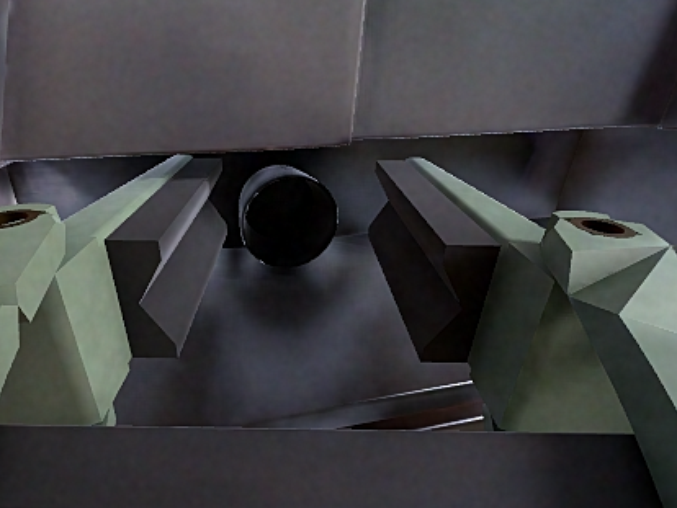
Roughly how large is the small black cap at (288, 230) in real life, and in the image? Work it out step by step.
Actual size ~ 3.0 cm
Edge pixels: (288, 167), (288, 267)
Size in the image = 267 - 167 = 100 px
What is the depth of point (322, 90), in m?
0.072
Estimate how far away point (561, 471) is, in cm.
2.1
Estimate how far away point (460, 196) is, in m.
0.067
